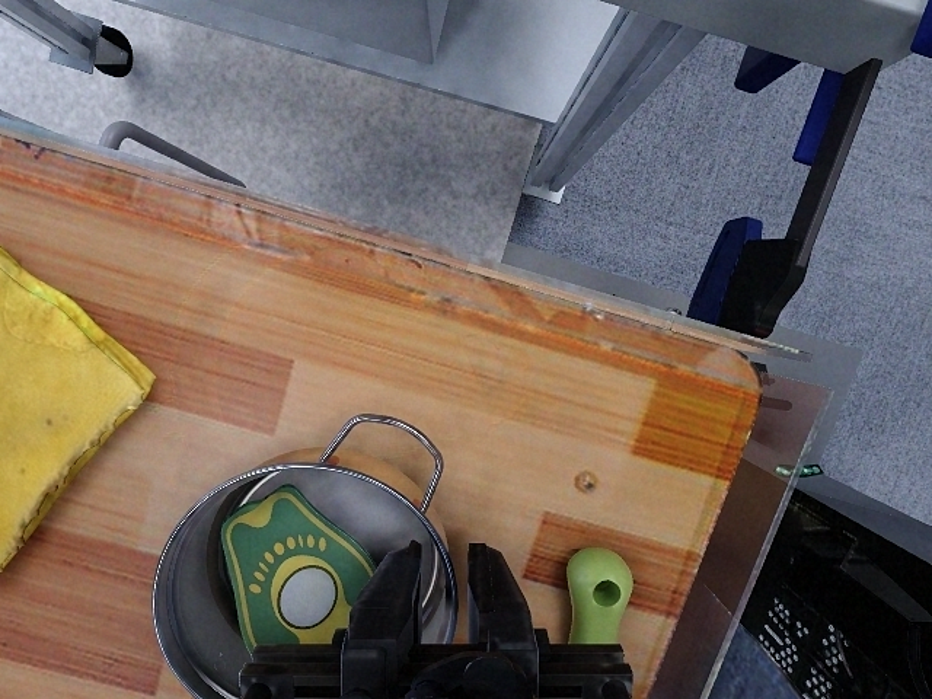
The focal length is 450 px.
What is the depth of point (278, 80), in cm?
65.5
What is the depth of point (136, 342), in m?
0.170
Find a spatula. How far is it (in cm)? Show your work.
Pixel: (591, 594)
Endpoints: (570, 595), (630, 595)
Size in pixels = 630 - 570 = 60 px
Physical size ≈ 2.1 cm
Depth = focal length × physical size / size in pixels = 450 × 2.1 / 60 = 15.8 cm
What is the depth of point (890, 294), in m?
0.706
